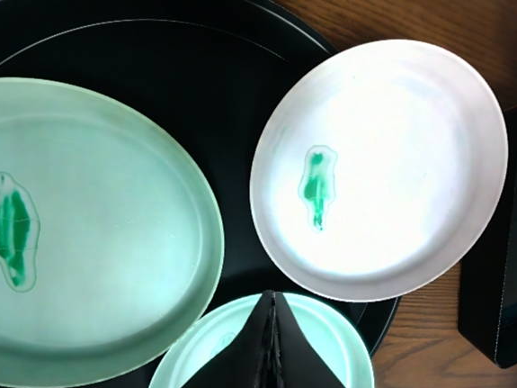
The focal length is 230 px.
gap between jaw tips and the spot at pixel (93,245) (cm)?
13.5 centimetres.
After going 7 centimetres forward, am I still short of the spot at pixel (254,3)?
Yep.
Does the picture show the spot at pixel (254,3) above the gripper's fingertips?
Yep.
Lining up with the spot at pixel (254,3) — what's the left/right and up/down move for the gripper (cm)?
Left: 1.4 centimetres and up: 13.0 centimetres.
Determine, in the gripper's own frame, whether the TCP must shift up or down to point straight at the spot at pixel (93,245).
Down.
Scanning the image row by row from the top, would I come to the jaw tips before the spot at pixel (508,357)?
Yep.
